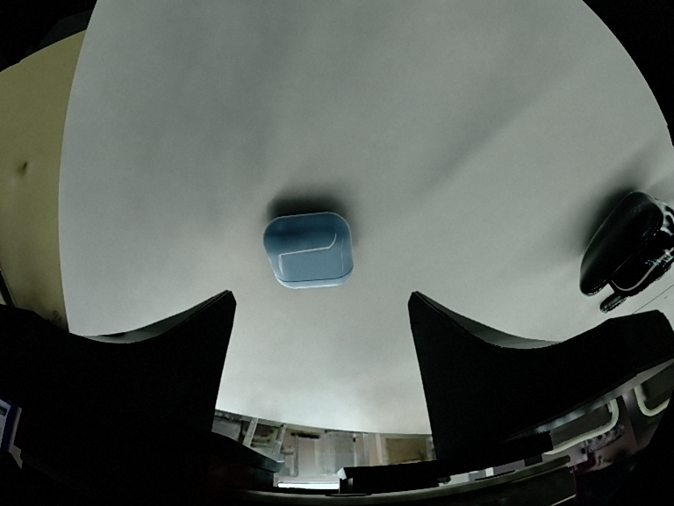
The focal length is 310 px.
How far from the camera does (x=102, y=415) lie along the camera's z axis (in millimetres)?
25

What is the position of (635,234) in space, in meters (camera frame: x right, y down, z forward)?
(0.171, -0.011, 0.122)

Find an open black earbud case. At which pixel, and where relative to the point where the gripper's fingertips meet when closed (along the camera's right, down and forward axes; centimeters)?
(615, 248), offset (17.5, -1.9, -0.7)

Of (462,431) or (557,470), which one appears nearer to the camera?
(557,470)

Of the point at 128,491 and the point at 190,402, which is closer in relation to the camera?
the point at 128,491

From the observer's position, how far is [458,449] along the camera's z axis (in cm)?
8.6

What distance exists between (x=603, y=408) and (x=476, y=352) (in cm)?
148.4

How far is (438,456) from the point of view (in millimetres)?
102

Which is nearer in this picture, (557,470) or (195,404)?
(557,470)

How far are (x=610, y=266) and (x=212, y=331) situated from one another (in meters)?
0.217

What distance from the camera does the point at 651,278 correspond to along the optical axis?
153 millimetres

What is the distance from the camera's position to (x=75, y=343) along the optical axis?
45 millimetres

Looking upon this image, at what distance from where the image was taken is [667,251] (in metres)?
0.136

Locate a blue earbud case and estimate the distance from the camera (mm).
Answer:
[309,235], 147 mm

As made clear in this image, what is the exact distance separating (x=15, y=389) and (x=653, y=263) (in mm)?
305

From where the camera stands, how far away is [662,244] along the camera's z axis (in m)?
0.137

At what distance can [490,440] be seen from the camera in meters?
0.068

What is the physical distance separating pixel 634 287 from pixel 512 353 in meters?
0.215

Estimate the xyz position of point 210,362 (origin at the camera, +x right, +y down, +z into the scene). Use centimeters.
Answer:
(-5.1, 4.4, 11.5)
